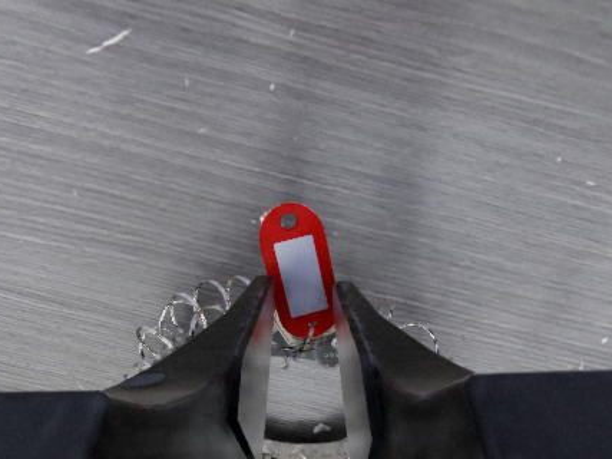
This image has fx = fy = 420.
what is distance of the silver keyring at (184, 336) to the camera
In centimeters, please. 18.4 cm
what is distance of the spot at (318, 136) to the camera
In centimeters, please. 21.9 cm
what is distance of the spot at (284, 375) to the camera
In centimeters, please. 24.8 cm
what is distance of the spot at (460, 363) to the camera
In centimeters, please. 24.0 cm
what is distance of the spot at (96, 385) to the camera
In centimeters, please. 25.7 cm
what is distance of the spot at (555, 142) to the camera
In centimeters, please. 21.2 cm
